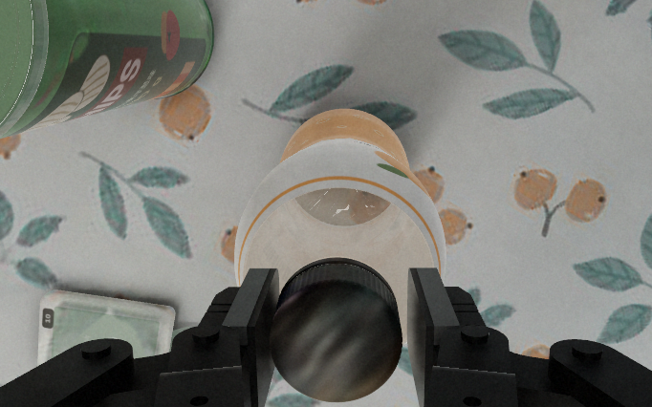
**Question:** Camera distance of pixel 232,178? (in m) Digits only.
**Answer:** 0.352

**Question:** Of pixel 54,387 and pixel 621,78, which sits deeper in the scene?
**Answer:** pixel 621,78

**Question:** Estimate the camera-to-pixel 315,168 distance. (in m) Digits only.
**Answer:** 0.181

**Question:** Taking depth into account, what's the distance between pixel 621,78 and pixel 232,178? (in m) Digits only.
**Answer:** 0.212

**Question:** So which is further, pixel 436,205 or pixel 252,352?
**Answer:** pixel 436,205

